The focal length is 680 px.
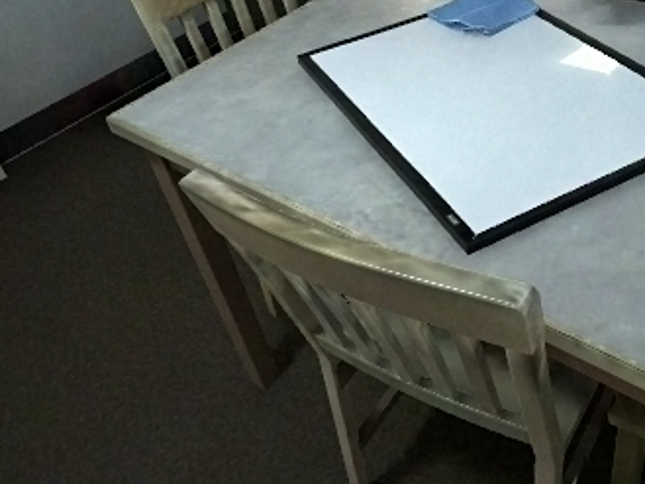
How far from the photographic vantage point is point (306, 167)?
982 millimetres

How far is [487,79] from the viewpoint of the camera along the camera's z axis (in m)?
1.04

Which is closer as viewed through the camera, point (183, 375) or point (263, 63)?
point (263, 63)

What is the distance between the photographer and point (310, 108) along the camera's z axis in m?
1.10

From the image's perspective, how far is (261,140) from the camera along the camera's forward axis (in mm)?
1057

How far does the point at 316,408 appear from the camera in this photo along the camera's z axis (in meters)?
1.59

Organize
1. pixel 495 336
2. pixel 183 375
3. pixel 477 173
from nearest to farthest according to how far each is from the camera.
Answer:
pixel 495 336 → pixel 477 173 → pixel 183 375

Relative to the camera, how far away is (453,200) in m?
0.84

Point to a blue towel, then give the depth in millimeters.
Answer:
(487,4), 1211 millimeters

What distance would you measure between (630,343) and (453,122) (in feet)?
1.44

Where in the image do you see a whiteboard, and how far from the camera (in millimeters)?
[567,98], 957 millimeters

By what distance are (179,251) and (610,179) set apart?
4.959ft

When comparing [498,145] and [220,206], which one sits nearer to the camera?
[220,206]

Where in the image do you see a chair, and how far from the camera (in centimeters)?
(412, 318), 68.9 centimeters

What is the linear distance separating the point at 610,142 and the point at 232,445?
42.74 inches

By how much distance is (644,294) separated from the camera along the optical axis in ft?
2.26

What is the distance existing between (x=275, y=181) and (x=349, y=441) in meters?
0.54

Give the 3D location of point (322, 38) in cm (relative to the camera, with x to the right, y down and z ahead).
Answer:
(0.1, -38.3, 127.6)

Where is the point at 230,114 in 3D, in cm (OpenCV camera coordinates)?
(-14.6, -20.7, 113.0)

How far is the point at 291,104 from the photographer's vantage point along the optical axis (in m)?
1.12
